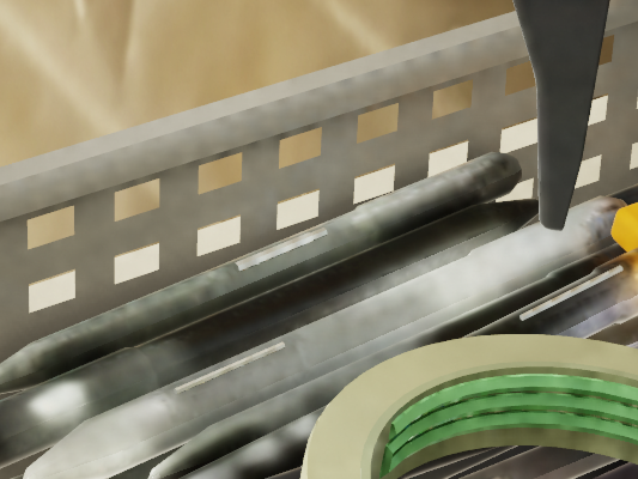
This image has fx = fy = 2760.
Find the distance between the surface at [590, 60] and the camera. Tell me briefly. The surface at [590, 60] appears at a camera distance of 378 mm.
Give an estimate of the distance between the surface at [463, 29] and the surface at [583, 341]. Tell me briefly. From the surface at [463, 29] to the surface at [583, 341] it is 92 mm.
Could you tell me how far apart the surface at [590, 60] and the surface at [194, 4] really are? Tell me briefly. Between the surface at [590, 60] and the surface at [194, 4], the distance is 735 mm.
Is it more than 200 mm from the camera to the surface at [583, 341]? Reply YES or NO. YES.
